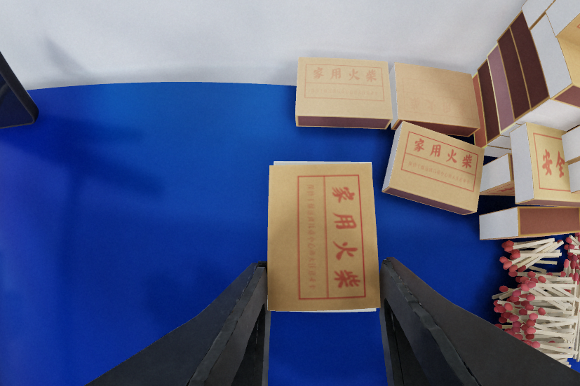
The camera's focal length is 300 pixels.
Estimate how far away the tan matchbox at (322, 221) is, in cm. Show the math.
True size ≈ 4.9 cm
Edge pixels: (321, 164), (324, 310)
Apparent size = sqrt((324 - 321)^2 + (310 - 164)^2) = 146 px
Distance = focal length * true size / apparent size = 300 * 4.9 / 146 = 10.1 cm
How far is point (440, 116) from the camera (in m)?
0.153
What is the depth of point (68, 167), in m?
0.146
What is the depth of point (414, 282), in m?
0.074
